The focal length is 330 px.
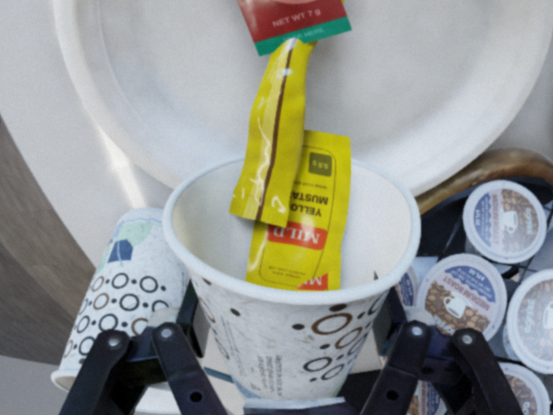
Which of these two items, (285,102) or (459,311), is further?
(459,311)

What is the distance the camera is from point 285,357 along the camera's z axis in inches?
3.76

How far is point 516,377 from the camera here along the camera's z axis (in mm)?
105

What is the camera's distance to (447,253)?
0.556 feet

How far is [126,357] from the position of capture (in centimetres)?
9.5

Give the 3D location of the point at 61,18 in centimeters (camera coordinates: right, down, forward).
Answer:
(-8.4, -7.4, 9.6)

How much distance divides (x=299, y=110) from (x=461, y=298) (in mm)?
119

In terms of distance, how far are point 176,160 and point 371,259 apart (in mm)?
103

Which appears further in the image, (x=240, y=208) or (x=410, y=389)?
(x=240, y=208)

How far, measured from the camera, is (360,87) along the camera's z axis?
0.495 ft

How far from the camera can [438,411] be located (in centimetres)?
13.2

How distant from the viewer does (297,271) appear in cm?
15.4

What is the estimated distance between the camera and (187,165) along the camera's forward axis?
0.527 feet

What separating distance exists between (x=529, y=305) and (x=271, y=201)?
0.424 feet

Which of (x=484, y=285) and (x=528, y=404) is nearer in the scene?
(x=528, y=404)

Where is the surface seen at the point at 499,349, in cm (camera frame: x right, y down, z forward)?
(18.8, 11.9, 21.9)

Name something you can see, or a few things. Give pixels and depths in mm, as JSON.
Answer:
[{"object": "paper cup", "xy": [282, 358], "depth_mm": 96}]

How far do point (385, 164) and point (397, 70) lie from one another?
0.175 feet
